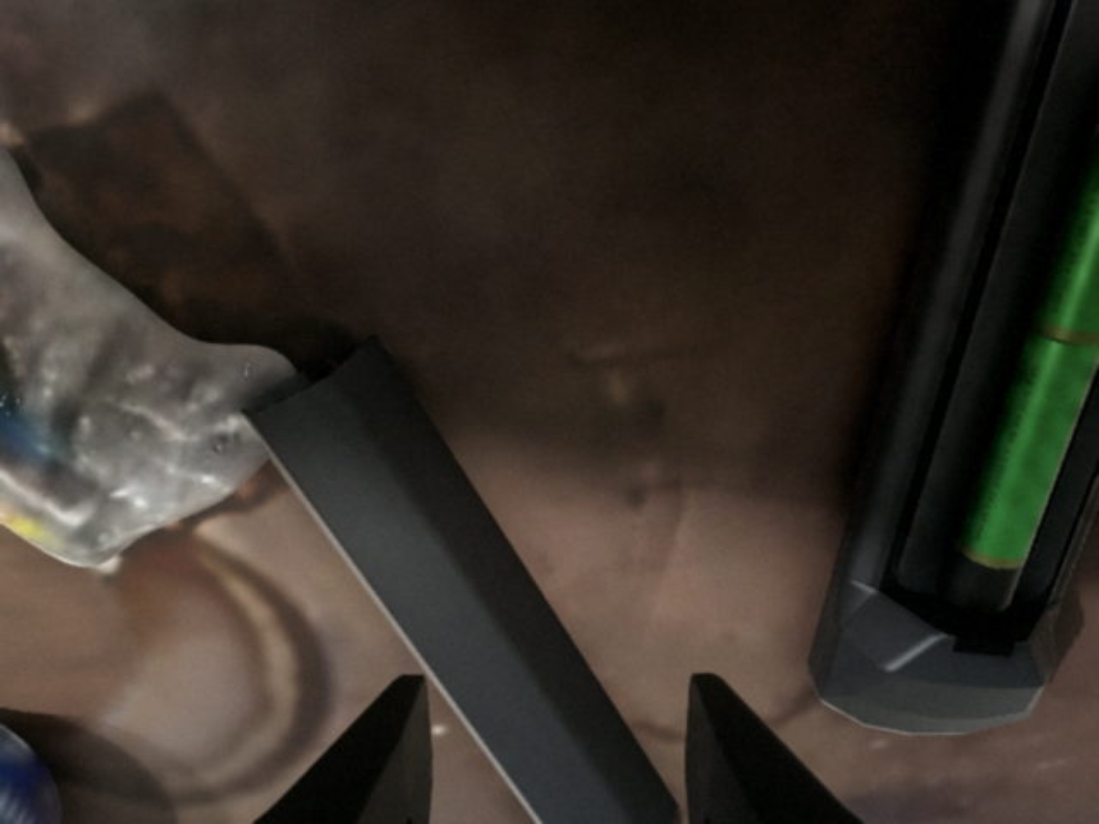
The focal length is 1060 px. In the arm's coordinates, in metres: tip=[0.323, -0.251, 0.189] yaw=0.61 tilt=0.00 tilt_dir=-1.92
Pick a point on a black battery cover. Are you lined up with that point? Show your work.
Black battery cover: pixel (435, 531)
Where the gripper would land: (560, 336)
Gap right in the picture ≈ -0.026 m
Gap up in the picture ≈ -0.039 m
Picture right, in the arm's axes = (cos(yaw), sin(yaw)) = (cos(0.61), sin(0.61)) = (0.820, 0.573)
Picture up, in the arm's axes = (-sin(yaw), cos(yaw)) = (-0.573, 0.820)
Move = gap right * picture right + gap up * picture up = -0.026 * (0.820, 0.573) + (-0.039) * (-0.573, 0.820) = (0.001, -0.047) m
Target = tip + move = (0.323, -0.251) + (0.001, -0.047) = (0.324, -0.298) m
Distance to move = sqrt(0.001^2 + (-0.047)^2) = 0.047 m
Lined up (within 0.02 m)? 0.047 >= 0.02, so no
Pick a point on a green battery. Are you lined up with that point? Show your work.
Green battery: pixel (989, 529)
Where the gripper would land: (560, 336)
Gap right in the picture ≈ 0.084 m
Gap up in the picture ≈ -0.032 m
Picture right, in the arm's axes = (cos(yaw), sin(yaw)) = (cos(0.61), sin(0.61)) = (0.820, 0.573)
Picture up, in the arm's axes = (-sin(yaw), cos(yaw)) = (-0.573, 0.820)
Move = gap right * picture right + gap up * picture up = 0.084 * (0.820, 0.573) + (-0.032) * (-0.573, 0.820) = (0.087, 0.022) m
Target = tip + move = (0.323, -0.251) + (0.087, 0.022) = (0.410, -0.229) m
Distance to move = sqrt(0.087^2 + 0.022^2) = 0.090 m
Lined up (within 0.02 m)? 0.090 >= 0.02, so no
